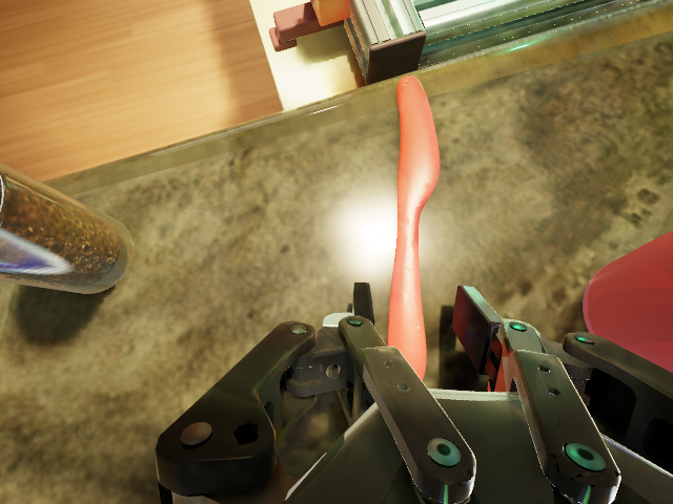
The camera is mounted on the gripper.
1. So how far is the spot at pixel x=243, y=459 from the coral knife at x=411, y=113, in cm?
18.9 centimeters.
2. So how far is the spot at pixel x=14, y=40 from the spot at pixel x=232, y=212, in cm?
177.6 centimeters.
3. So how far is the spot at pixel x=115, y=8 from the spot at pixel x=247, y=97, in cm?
64.6 centimeters.
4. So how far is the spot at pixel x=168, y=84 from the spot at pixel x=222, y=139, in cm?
130.2 centimeters.
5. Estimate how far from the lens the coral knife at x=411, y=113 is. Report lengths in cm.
20.4 centimeters.
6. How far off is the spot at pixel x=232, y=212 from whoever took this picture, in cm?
19.9 centimeters.
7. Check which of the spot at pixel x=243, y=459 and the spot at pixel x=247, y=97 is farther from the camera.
The spot at pixel x=247, y=97.
